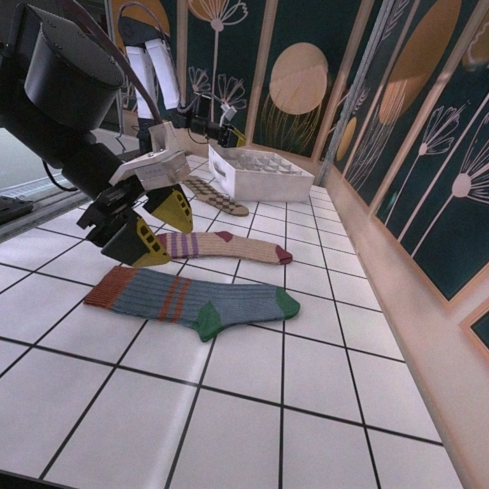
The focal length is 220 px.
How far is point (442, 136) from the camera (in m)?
0.39
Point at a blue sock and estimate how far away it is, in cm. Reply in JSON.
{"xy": [181, 321], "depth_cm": 31.3}
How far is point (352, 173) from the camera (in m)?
0.79
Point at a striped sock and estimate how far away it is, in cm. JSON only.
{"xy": [226, 243], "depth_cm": 49.1}
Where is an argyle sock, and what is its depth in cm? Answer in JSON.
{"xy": [229, 207], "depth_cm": 64.8}
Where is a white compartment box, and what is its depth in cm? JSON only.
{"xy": [234, 172], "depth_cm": 66.5}
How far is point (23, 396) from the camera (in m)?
0.22
